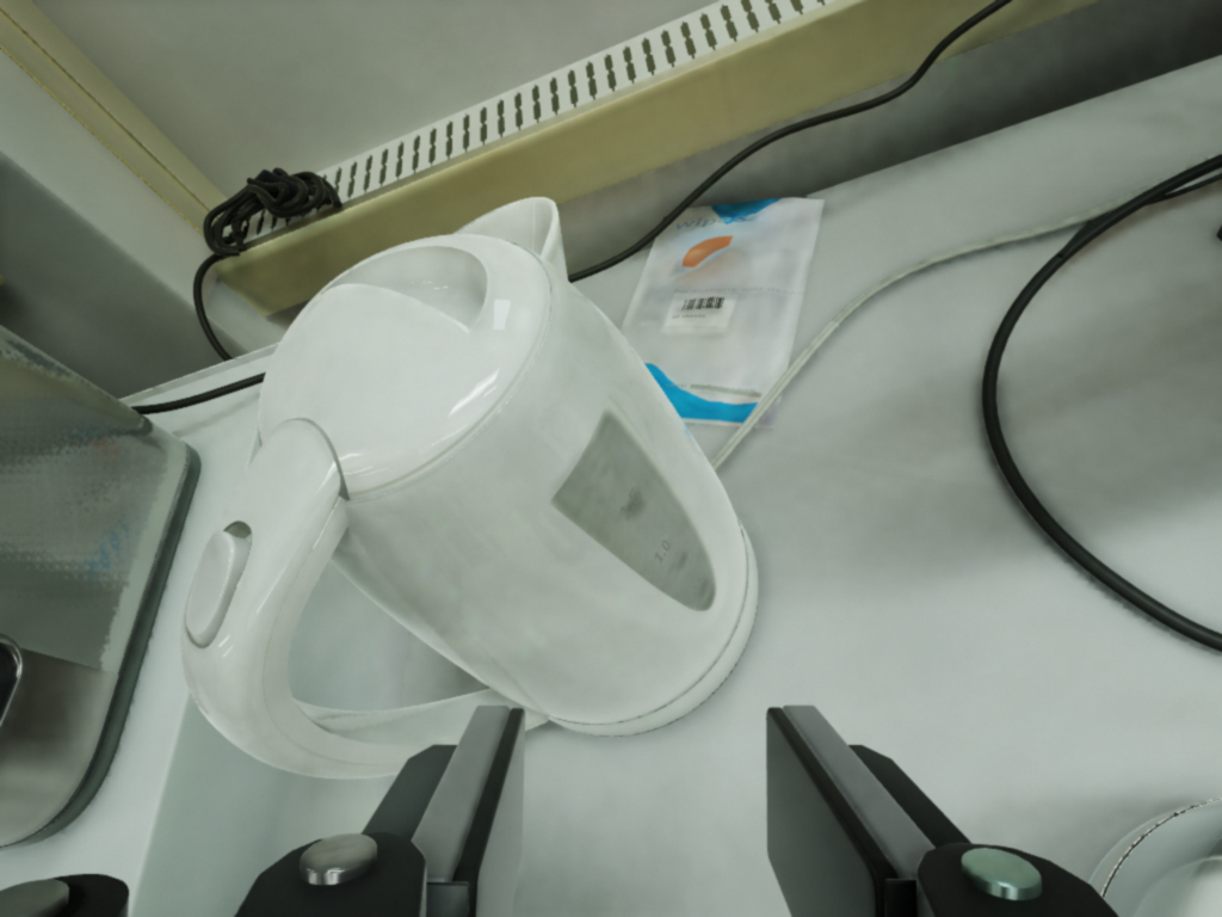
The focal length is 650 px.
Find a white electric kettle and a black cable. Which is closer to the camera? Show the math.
White electric kettle: at (551, 570), depth ~ 20.7 cm
Black cable: at (1043, 522), depth ~ 32.2 cm
Compare the depths: 20.7 < 32.2
Answer: white electric kettle
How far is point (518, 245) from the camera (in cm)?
22.1
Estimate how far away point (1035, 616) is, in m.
0.308
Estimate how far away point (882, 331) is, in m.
0.418
